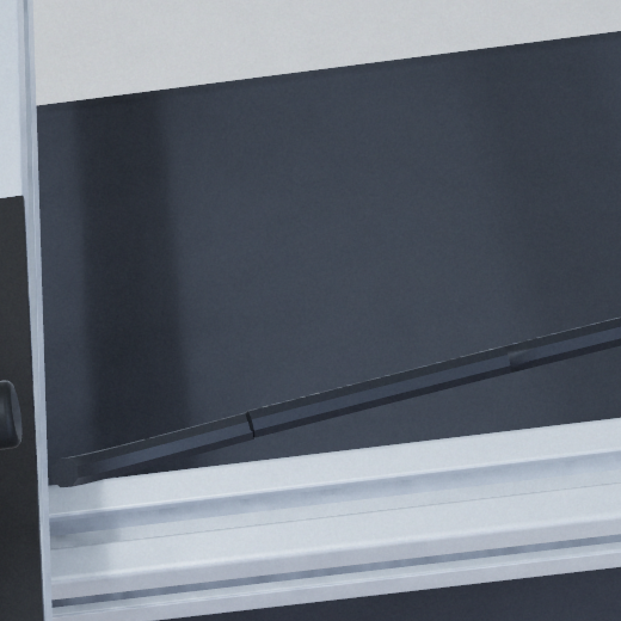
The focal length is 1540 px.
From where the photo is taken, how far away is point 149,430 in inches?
14.77

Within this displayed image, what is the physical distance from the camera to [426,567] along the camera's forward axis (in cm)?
27.4

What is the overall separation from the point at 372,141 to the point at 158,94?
6.4 cm

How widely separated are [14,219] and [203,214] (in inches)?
5.89

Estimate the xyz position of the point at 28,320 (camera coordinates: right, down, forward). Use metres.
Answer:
(-0.047, 0.002, 0.255)

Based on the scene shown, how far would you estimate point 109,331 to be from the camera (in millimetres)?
394

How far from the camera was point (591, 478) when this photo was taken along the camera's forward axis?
0.28m

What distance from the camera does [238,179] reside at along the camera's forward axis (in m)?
0.42

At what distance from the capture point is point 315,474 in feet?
0.89

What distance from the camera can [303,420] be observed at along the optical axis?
8.57 inches

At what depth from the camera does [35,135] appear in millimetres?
318

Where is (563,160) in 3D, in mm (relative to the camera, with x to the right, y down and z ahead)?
(67, -40, 422)

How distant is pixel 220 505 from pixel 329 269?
0.456ft

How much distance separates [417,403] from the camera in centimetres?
37.7

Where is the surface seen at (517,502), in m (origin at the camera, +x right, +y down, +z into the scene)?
(0.036, 0.033, 0.266)
